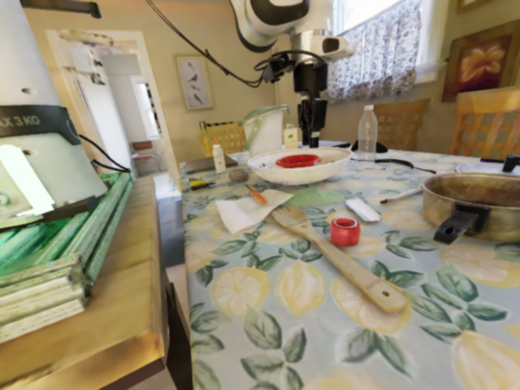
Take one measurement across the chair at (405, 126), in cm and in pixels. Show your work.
Real size ~ 30.1 cm
Edge pixels: (403, 101), (407, 145)
Size in pixels = sqrt((407 - 403)**2 + (145 - 101)**2) = 44 px
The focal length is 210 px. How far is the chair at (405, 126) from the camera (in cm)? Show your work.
Distance from the camera = focal length * real size / size in pixels = 210 * 30.1 / 44 = 143.7 cm
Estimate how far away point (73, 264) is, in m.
0.18
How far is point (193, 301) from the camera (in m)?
0.25
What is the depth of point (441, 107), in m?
1.41
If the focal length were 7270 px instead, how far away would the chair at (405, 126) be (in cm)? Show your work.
Distance from the camera = focal length * real size / size in pixels = 7270 * 30.1 / 44 = 4973.3 cm
